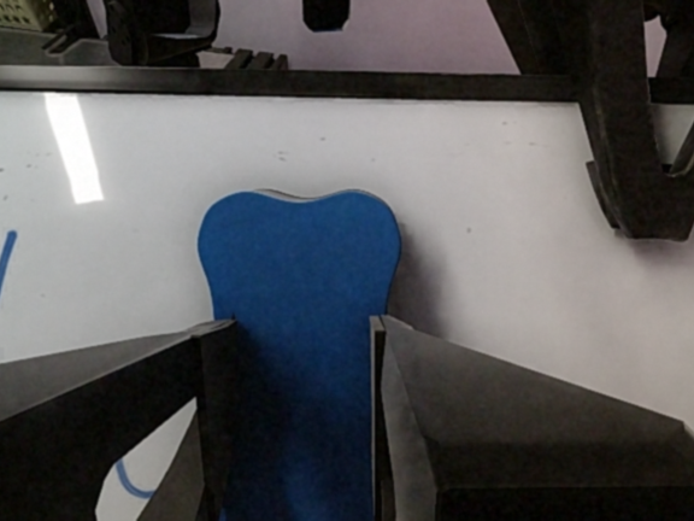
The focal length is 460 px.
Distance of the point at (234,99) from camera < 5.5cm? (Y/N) N
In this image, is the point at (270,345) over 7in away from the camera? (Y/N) N
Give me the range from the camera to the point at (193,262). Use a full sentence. The point at (193,262) sits 10.7cm from the camera.
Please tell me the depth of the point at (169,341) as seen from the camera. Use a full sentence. From the viewpoint of this photo, the point at (169,341) is 6.7cm away.
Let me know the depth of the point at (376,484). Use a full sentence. The distance from the camera to the point at (376,484) is 7.9cm.
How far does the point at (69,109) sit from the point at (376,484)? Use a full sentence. In the real scene, the point at (376,484) and the point at (69,109) are separated by 10.4cm, point to point.
